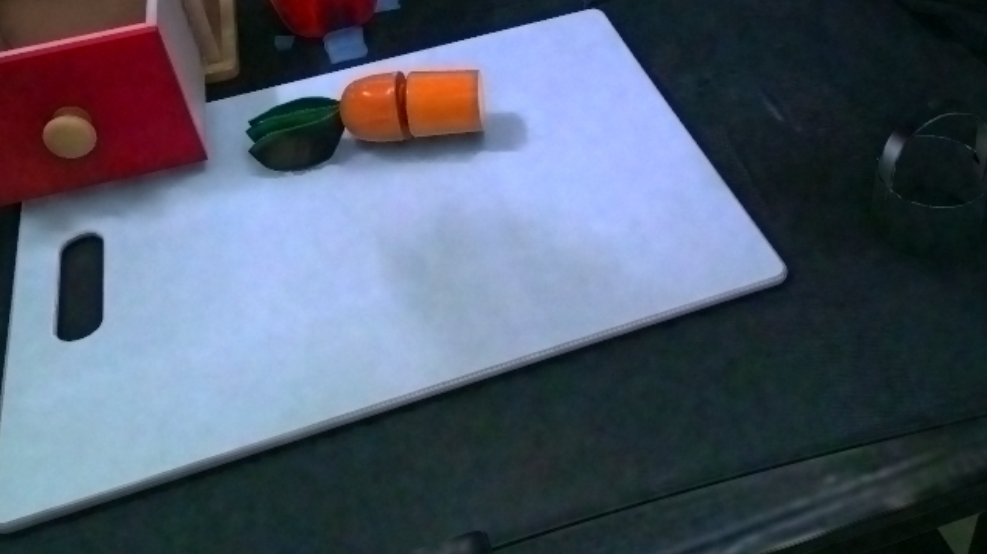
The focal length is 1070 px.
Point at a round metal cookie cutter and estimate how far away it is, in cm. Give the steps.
Location: (890, 211)
Edge pixels: (923, 259), (942, 99)
Apparent size = sqrt((942 - 923)^2 + (259 - 99)^2) = 161 px
Real size ≈ 8.1 cm
Distance = focal length * real size / apparent size = 1070 * 8.1 / 161 = 53.8 cm
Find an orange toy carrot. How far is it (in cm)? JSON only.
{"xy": [311, 124], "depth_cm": 59.6}
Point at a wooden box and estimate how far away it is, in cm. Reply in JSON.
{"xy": [58, 6], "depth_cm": 65.3}
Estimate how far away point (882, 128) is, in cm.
61.3
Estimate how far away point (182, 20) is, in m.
0.643
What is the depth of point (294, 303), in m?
0.524
